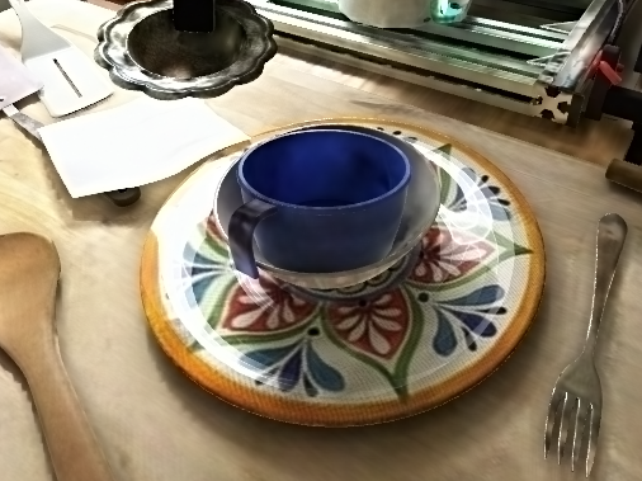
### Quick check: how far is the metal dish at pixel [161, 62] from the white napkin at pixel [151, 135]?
20.9 cm

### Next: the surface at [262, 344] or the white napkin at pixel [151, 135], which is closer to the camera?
The surface at [262, 344]

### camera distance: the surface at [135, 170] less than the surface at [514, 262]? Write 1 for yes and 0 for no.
0

